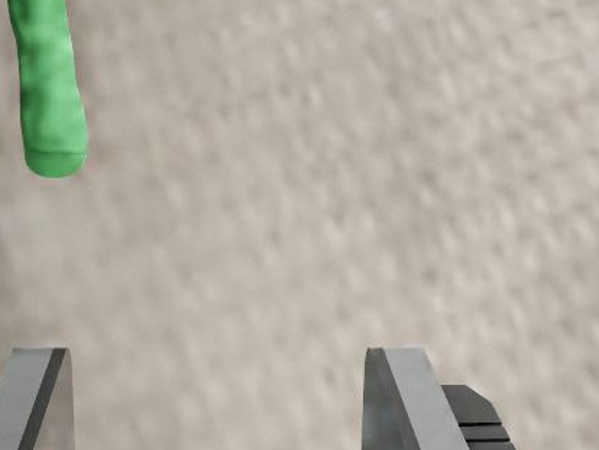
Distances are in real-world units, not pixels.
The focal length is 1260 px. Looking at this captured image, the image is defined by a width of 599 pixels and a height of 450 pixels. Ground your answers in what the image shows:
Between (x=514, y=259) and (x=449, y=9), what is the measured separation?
65 mm

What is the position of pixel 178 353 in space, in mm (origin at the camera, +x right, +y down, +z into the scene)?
(-27, 29, 284)

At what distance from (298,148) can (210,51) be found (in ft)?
0.11

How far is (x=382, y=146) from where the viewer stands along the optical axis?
0.30 m

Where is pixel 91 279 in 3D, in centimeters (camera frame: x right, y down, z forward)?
(-4.8, 1.3, 28.8)

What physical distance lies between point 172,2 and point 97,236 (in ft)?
0.21

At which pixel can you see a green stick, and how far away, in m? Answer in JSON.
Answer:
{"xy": [36, 2], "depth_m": 0.272}

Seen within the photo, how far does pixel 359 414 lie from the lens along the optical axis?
0.928 feet

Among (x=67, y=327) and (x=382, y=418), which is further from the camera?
(x=67, y=327)

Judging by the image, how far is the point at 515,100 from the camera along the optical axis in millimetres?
308

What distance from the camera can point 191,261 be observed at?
0.29 meters

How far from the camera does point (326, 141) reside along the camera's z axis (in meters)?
0.30

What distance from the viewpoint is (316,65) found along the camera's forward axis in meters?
0.31

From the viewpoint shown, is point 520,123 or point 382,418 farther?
point 520,123

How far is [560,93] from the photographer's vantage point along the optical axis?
0.31m

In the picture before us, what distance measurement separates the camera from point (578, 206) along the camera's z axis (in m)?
0.30

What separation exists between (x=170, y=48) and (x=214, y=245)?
51 mm

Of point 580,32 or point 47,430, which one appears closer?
point 47,430
